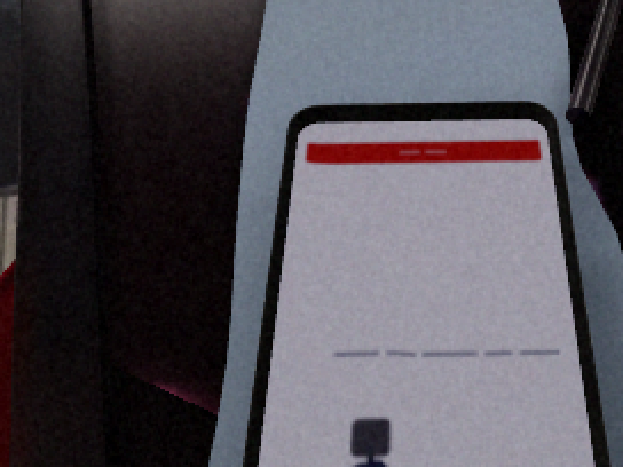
How far into the scene is the point at (239,259), counting from the camera? I need it in cm. Round it. Return JSON. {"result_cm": 20}
The point at (321,26) is further than the point at (541,371) by how much? I need it in cm. Round it. Return JSON. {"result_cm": 11}
Please identify which of the point at (312,257) and the point at (399,465) is nearest the camera. Return JSON. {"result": "point at (399,465)"}
Say the depth of the point at (546,161). I need it in cm. Round it. Return JSON. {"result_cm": 17}
Work out how far the point at (434,195) is from the camera's viewpoint. I need it in cm. Round it. Return JSON. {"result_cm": 17}
